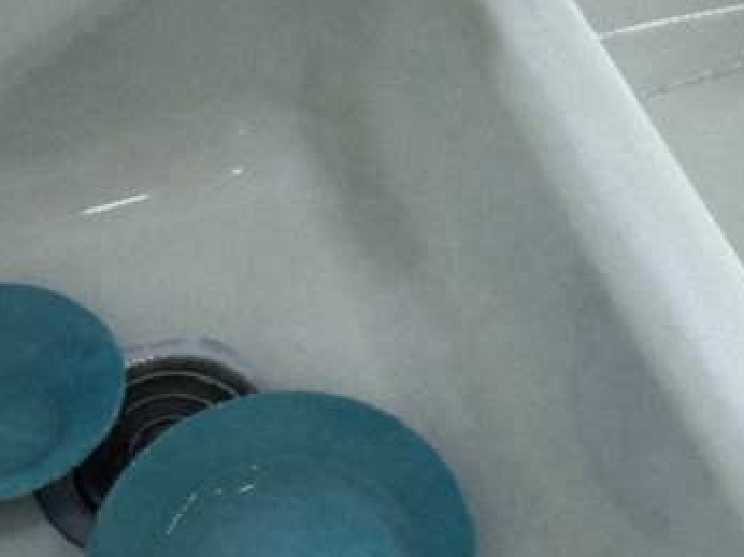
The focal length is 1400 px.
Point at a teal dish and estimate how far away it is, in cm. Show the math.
Pixel: (306, 525)
Opposite edges: (83, 554), (477, 554)
Size in the image = 477 - 83 = 394 px
Actual size ~ 14.6 cm
Distance = focal length * actual size / size in the image = 1400 * 14.6 / 394 = 51.9 cm
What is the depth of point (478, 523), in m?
0.57
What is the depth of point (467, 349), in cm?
58.5
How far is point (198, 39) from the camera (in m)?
0.61
